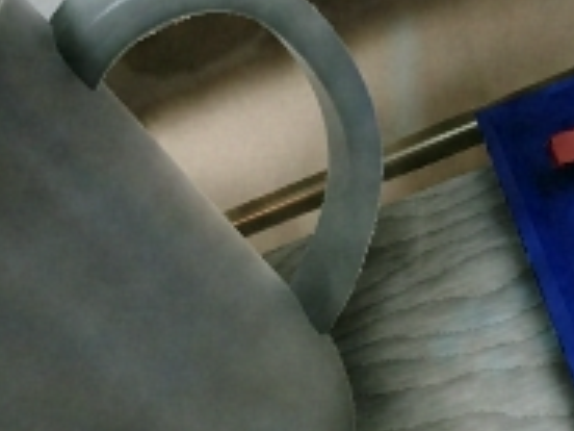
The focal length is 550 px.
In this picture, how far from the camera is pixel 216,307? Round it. I'd estimate 0.07 m.
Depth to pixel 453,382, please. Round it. The camera is 0.09 m from pixel 453,382.
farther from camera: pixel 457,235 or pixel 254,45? Farther: pixel 254,45
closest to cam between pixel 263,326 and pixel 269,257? Pixel 263,326 is closer.
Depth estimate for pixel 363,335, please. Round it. About 0.11 m from the camera.
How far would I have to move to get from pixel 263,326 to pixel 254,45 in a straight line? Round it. Best guess: 0.09 m.
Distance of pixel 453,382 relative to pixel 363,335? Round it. 0.02 m or so.
